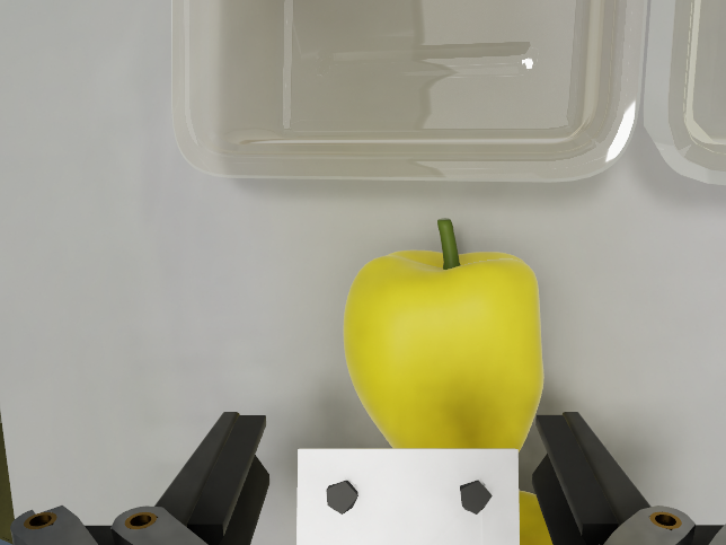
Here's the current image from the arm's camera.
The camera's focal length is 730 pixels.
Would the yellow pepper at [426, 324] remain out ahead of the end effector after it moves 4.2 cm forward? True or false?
False.
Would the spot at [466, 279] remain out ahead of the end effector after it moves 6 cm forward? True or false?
False.
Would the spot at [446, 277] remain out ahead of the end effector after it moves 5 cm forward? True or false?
False.
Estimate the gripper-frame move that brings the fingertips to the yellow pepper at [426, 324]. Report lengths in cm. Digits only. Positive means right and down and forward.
[0.8, -2.5, 2.5]
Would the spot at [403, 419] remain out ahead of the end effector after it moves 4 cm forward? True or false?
False.
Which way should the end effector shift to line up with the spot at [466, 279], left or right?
right
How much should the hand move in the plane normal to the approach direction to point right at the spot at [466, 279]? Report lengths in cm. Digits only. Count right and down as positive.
[2.1, -3.9]
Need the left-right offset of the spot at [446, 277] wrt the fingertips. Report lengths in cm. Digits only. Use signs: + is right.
1.5
